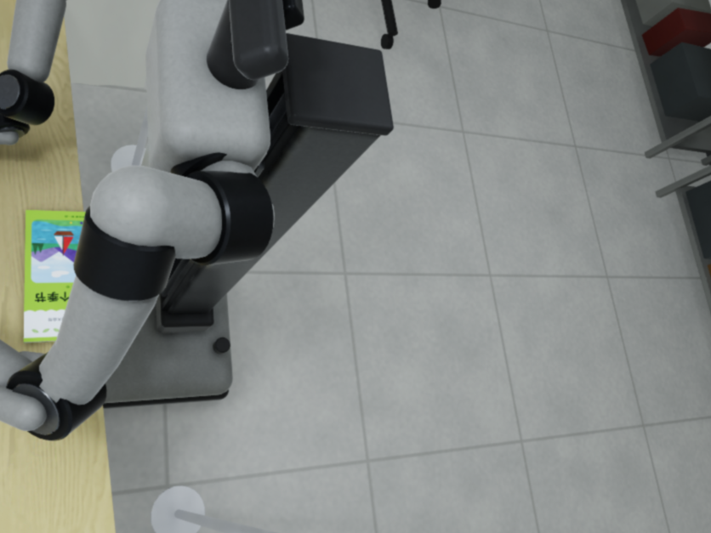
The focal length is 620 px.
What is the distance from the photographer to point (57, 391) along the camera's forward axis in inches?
24.69

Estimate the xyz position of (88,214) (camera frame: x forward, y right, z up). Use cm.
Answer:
(54.1, -23.8, 4.6)

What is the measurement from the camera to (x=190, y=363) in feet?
5.08

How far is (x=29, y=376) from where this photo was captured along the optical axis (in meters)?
0.64

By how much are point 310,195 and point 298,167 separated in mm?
94

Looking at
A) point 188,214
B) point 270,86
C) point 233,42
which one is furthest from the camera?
point 270,86

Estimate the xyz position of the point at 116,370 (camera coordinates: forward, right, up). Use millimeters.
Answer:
(1465, -577, -251)

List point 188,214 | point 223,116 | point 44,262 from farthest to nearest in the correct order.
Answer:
point 44,262, point 223,116, point 188,214

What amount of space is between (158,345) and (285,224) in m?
0.72

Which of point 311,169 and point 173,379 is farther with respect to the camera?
point 173,379

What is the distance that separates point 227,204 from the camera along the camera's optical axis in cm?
58.8

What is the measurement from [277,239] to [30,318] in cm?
40.3

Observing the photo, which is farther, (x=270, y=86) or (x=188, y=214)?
(x=270, y=86)

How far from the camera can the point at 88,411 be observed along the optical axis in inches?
26.39

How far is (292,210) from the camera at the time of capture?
92.5 centimetres

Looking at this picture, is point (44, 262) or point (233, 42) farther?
point (44, 262)

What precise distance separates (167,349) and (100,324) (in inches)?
39.32

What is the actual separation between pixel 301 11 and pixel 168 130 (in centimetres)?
17.5

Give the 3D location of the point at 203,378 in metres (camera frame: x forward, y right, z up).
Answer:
(1.550, -0.387, -0.285)

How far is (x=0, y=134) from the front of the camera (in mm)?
857

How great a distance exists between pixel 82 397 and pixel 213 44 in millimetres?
390

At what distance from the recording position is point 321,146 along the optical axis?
0.74 metres

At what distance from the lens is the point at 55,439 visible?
658 mm
